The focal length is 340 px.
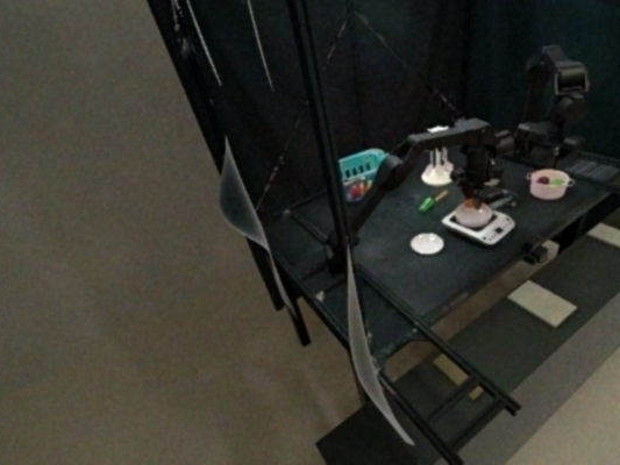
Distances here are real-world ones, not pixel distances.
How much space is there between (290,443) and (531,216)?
1277 millimetres

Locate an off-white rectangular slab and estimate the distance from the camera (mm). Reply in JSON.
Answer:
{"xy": [546, 306], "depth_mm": 952}

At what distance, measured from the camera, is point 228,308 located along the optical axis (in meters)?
2.134

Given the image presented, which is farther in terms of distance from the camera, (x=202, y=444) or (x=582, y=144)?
(x=202, y=444)

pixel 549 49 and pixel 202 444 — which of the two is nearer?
pixel 549 49

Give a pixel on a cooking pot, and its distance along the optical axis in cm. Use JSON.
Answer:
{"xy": [558, 192], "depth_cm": 110.6}

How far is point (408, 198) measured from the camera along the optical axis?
1.316 metres

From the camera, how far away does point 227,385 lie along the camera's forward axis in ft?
5.625

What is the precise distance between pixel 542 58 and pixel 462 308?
1188mm

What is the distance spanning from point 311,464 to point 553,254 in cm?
169.4

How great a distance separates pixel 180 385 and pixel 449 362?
4.664 ft

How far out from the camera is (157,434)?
159.9cm

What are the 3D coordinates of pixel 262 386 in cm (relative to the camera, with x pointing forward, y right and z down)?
(166.6, -22.6, 74.5)

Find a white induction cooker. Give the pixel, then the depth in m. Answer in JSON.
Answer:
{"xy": [501, 223], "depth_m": 1.044}

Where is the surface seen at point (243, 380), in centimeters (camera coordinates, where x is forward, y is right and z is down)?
(171.4, -32.4, 73.6)

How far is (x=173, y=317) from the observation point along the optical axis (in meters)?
2.175

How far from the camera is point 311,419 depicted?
1489 millimetres

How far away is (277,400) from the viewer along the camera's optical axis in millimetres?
1592

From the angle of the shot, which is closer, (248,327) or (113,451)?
(113,451)

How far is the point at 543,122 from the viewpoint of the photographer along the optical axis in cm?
97.0

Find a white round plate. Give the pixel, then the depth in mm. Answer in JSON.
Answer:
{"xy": [420, 243], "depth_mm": 1094}
